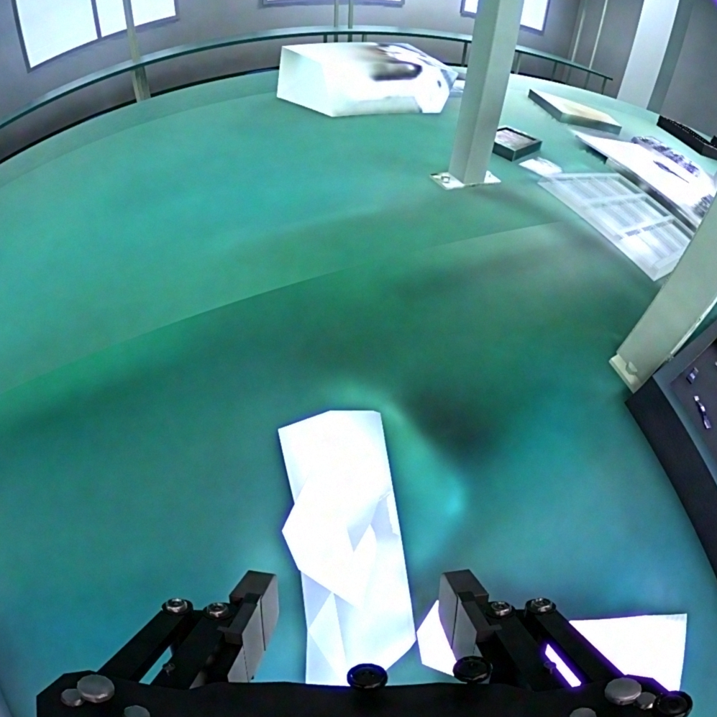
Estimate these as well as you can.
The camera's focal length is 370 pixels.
[request] how far is the folded white paper at pixel (362, 611) from the large white sheet at pixel (663, 182) in real life
(in inches) Leave out the unit.
[reply] 33.8
[request] In the actual world, the spot at (682, 213) is how far from the large white block at pixel (367, 78) in inches? Leave out the unit.
[reply] 24.2
[request] Depth to the folded white paper at pixel (362, 611), please. (in inches) Leave out the unit.
[reply] 6.0
